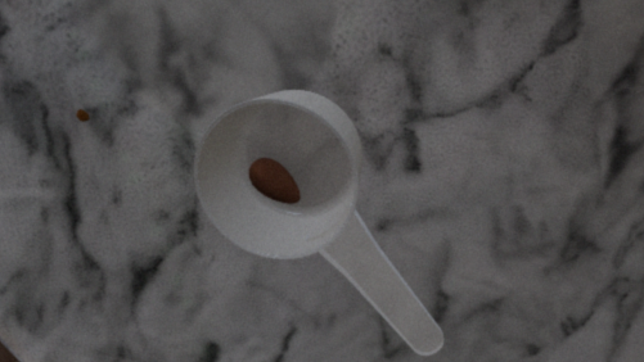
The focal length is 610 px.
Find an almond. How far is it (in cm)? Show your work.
Pixel: (269, 176)
Edges: (253, 161), (294, 202)
Apparent size = sqrt((294 - 253)^2 + (202 - 161)^2) = 58 px
Real size ≈ 2.0 cm
Depth = focal length * real size / apparent size = 610 * 2.0 / 58 = 21.0 cm
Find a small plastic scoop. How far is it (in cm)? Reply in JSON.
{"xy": [316, 154], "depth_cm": 21.6}
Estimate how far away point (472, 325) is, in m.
0.239
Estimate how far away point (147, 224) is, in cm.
22.6
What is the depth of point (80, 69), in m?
0.208
